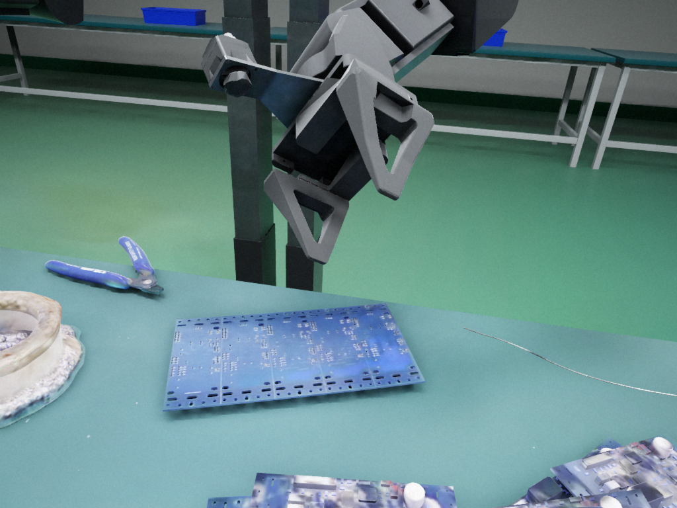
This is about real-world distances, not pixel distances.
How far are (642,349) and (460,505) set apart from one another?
0.250 meters

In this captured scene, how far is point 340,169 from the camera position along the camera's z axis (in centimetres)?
36.6

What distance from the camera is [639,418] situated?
35.2 cm

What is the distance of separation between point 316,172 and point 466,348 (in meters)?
0.197

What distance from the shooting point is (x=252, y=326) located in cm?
40.9

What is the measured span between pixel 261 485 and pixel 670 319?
195.3 centimetres

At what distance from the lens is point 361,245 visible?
213.6cm

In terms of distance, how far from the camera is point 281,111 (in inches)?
13.52

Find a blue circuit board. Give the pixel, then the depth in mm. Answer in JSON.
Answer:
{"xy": [316, 346], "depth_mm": 390}

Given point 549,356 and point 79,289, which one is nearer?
point 549,356

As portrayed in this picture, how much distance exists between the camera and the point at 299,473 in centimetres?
29.8

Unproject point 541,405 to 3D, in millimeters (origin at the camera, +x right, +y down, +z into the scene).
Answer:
(152, 113, 359)

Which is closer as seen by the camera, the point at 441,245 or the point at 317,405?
the point at 317,405

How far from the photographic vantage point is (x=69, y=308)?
43.5 centimetres

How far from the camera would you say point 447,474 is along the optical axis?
30.2 centimetres

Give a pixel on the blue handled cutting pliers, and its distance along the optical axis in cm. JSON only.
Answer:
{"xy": [135, 254], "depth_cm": 50.3}

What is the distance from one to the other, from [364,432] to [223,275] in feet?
5.250

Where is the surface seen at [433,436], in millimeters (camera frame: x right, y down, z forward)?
(65, 125, 328)

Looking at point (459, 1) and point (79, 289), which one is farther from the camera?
point (459, 1)
